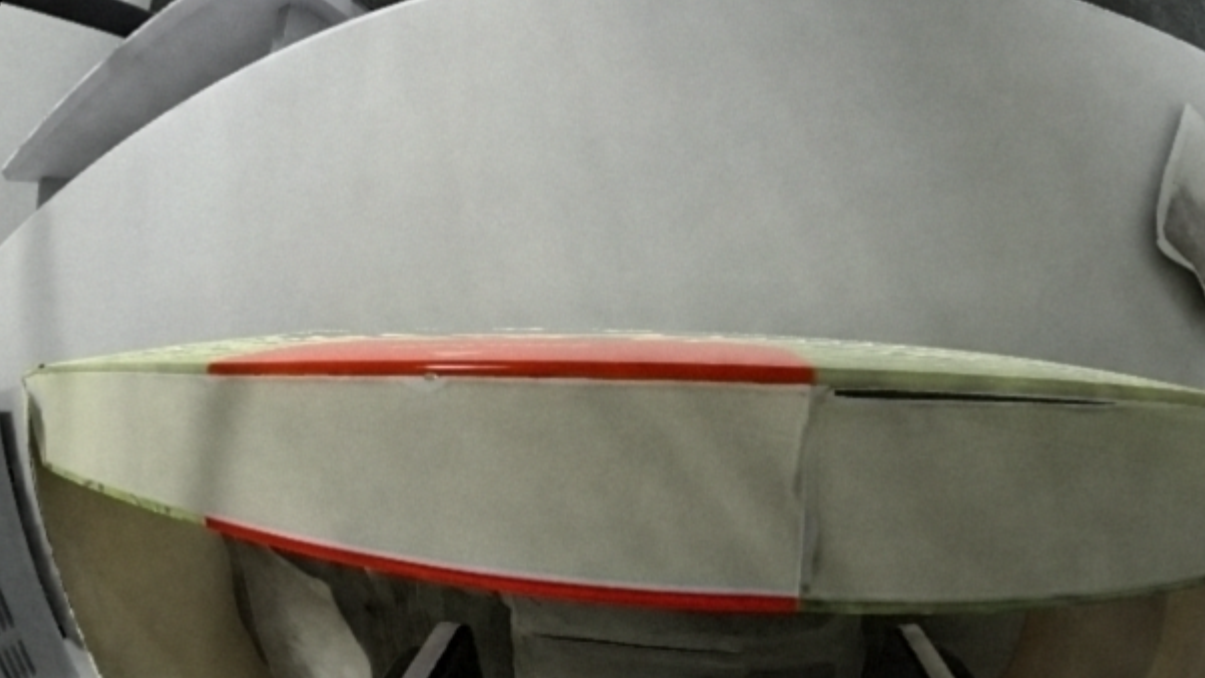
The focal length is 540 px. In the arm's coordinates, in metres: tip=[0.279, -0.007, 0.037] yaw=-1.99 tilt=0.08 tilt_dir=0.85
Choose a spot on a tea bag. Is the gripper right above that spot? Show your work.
Tea bag: at (1201, 219)
Going straight down, the gripper lands at: (678, 624)
Error right in the picture ≈ 0.202 m
Error up in the picture ≈ 0.121 m
Picture right, in the arm's axes = (cos(yaw), sin(yaw)) = (cos(-1.99), sin(-1.99)) = (-0.407, -0.913)
Picture up, in the arm's axes = (-sin(yaw), cos(yaw)) = (0.913, -0.407)
Move = error right · picture right + error up · picture up = 0.202 · (-0.407, -0.913) + 0.121 · (0.913, -0.407) = (0.028, -0.234) m
New position = tip + move = (0.279, -0.007) + (0.028, -0.234) = (0.307, -0.241) m
Distance to move = √(0.028² + (-0.234)²) = 0.236 m
Lined up (within 0.02 m)? 0.236 ≥ 0.02, so no
